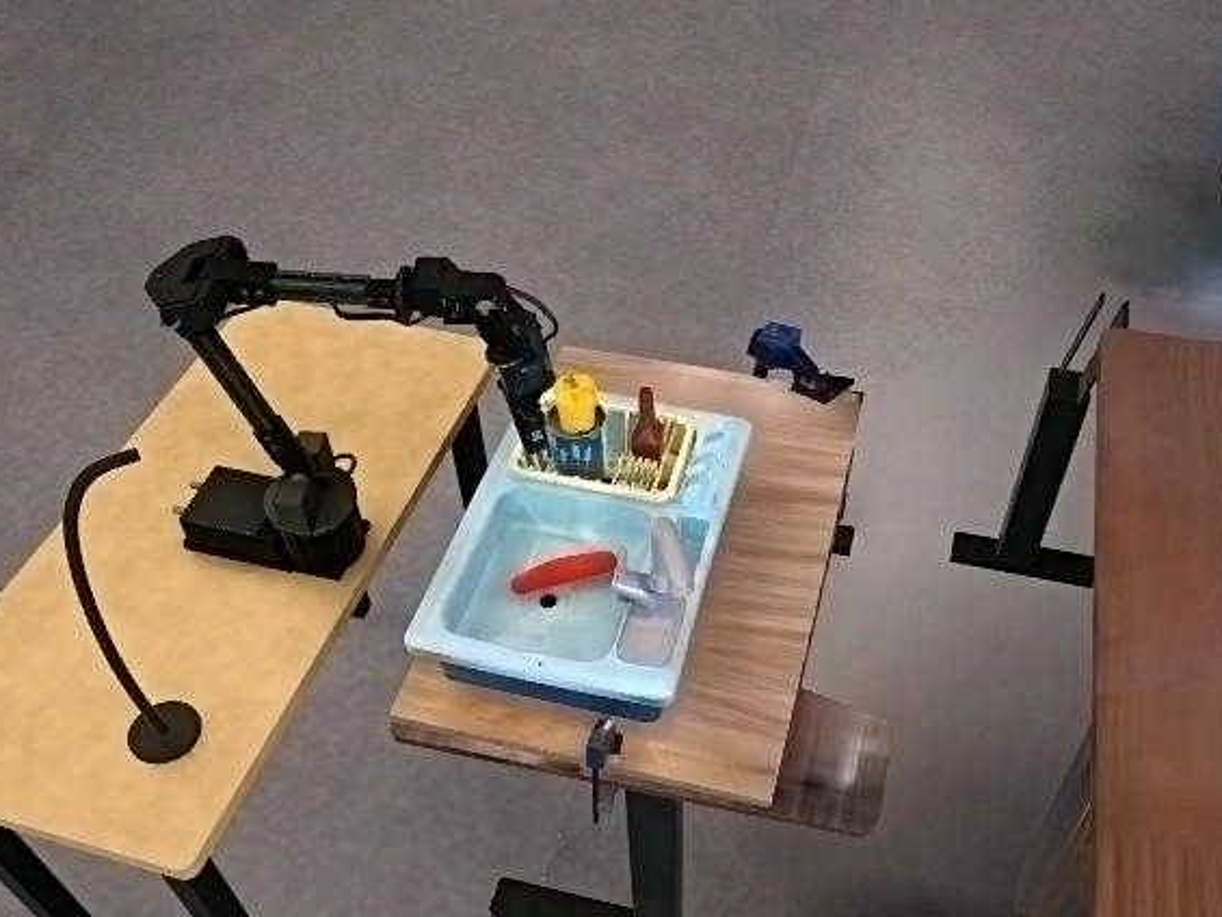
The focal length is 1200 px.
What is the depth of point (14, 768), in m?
1.200
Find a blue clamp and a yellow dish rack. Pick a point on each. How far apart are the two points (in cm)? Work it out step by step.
Blue clamp: pixel (814, 386), depth ≈ 148.6 cm
Yellow dish rack: pixel (680, 431), depth ≈ 135.6 cm
Gap across the image ≈ 18.0 cm
Depth gap = 148.6 − 135.6 = 13.0 cm
Straight-line distance = √(gap across the image² + depth gap²) = √(18.0² + 13.0²) = 22.2 cm
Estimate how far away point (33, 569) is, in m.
1.366
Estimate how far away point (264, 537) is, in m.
1.328
